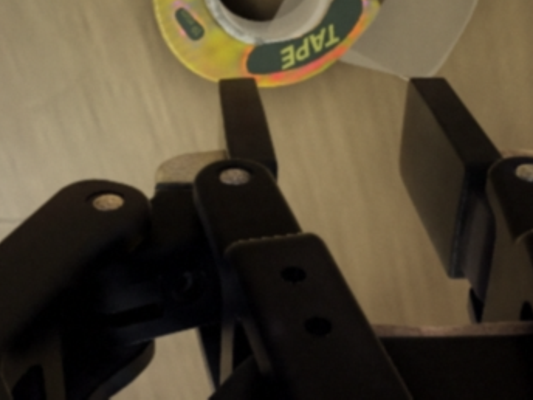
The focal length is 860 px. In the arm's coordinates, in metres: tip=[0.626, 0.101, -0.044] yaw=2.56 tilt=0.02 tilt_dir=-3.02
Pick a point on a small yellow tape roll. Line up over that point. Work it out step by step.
Small yellow tape roll: at (414, 27)
Going straight down, the gripper lands at: (297, 43)
Gap right in the picture ~ 0.028 m
Gap up in the picture ~ 0.004 m
Picture right, in the arm's axes = (cos(yaw), sin(yaw)) = (cos(2.56), sin(2.56)) = (-0.836, 0.549)
Picture up, in the arm's axes = (-sin(yaw), cos(yaw)) = (-0.549, -0.836)
Move = gap right * picture right + gap up * picture up = 0.028 * (-0.836, 0.549) + 0.004 * (-0.549, -0.836) = (-0.026, 0.012) m
Target = tip + move = (0.626, 0.101) + (-0.026, 0.012) = (0.600, 0.113) m
Length of the move = sqrt((-0.026)**2 + 0.012**2) = 0.029 m
Lined up to begin with (within 0.02 m)? 0.029 >= 0.02, so no
